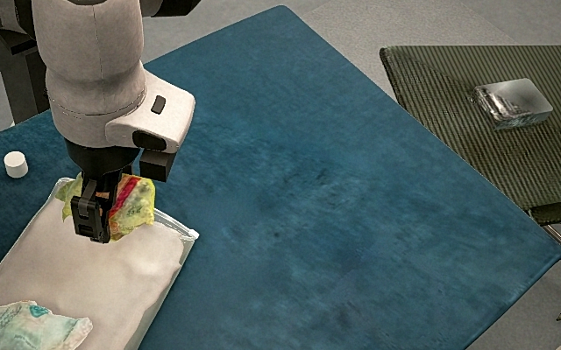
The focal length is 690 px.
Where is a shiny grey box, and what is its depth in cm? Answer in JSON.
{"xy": [497, 107], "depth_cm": 144.4}
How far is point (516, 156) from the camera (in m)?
1.41
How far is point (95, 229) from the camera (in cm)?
69.9
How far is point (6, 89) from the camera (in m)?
1.24
